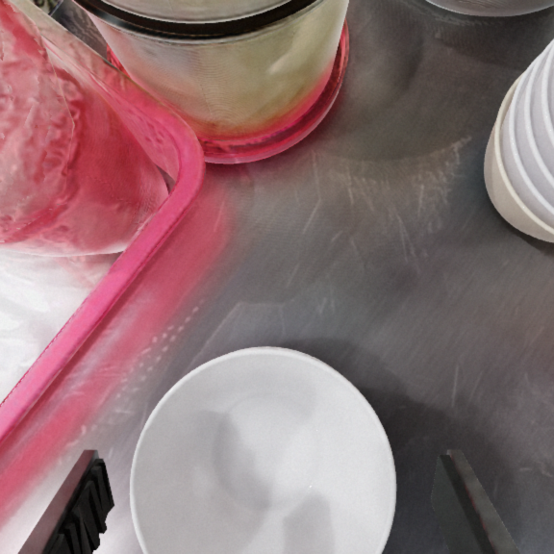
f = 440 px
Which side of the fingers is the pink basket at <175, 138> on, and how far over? That's 43 mm to the left.
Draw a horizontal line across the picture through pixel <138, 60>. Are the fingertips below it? Yes.
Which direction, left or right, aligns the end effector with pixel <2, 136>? For pixel <2, 136>, it's left.
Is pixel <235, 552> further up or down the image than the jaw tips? Pixel <235, 552> is further down in the image.
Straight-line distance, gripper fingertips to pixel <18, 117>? Around 126 mm to pixel <18, 117>.
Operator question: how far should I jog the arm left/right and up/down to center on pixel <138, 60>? Roughly 53 mm to the left and 120 mm up.
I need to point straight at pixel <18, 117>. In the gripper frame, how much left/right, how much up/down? In the tool frame, pointing the fingers straight at pixel <18, 117> calls for a shift of 70 mm to the left and 101 mm up.
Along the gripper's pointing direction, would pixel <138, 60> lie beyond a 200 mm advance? No.
